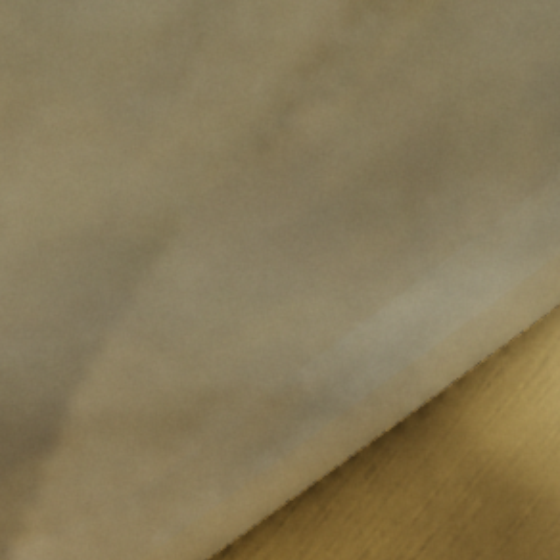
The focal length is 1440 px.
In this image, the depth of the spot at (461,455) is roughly 269mm.
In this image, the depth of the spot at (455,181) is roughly 210mm.
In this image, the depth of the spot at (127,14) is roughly 144mm.
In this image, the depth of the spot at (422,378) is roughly 258mm.
